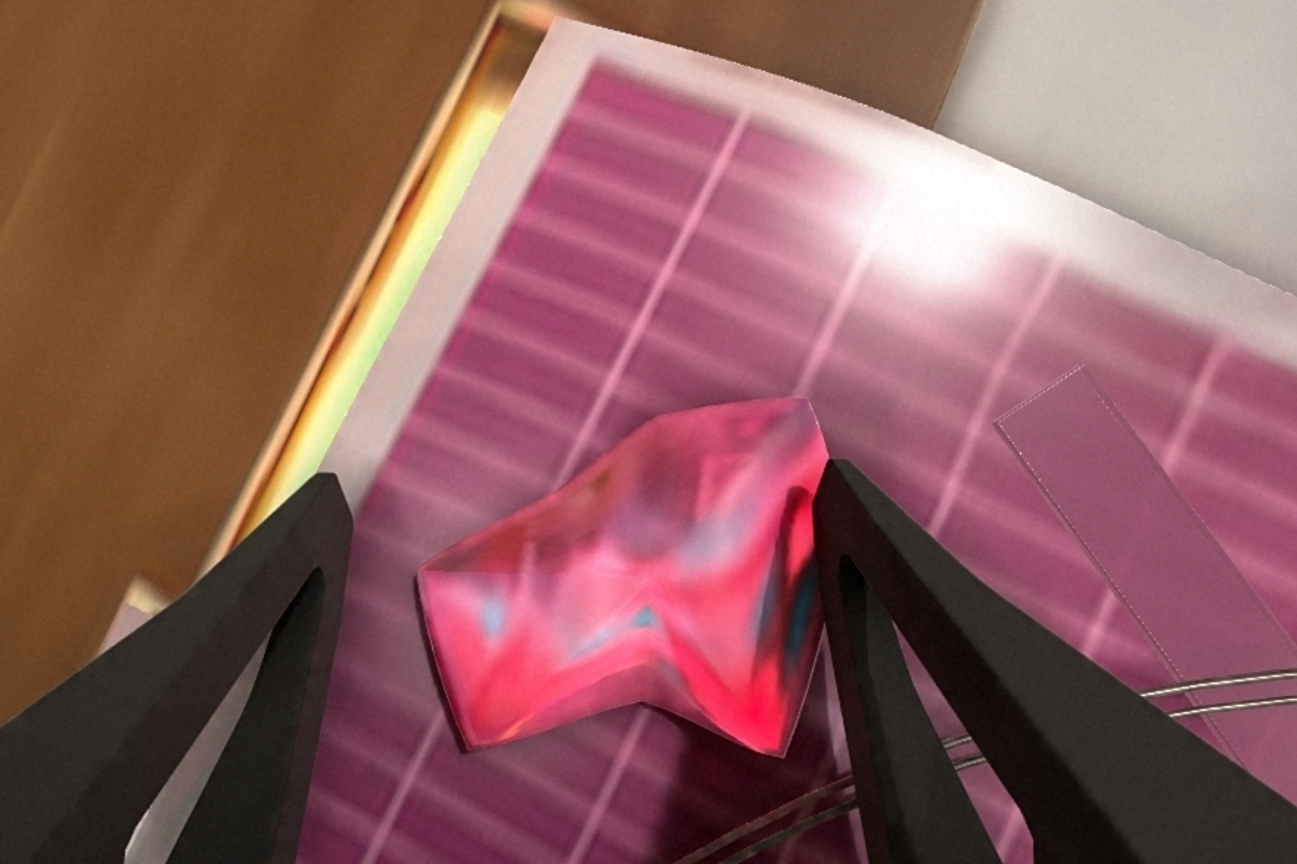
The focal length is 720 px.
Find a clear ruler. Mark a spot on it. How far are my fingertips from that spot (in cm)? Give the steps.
Where the fingertips would meet: at (580, 489), depth ≈ 12.0 cm
Clear ruler: at (1196, 605), depth ≈ 11.9 cm
Forward = object depth - fingertip depth = 11.9 - 12.0 = -0.1 cm
Right of the fingertips ≈ 10.2 cm
Down from the fingertips ≈ 1.9 cm
Total distance = √(forward² + right² + down²) = √((-0.1)² + 10.2² + 1.9²) = 10.4 cm
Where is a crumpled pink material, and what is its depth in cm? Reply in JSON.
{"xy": [680, 518], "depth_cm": 11.7}
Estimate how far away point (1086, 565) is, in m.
0.12
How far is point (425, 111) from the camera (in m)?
0.14
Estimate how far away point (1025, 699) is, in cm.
6.7
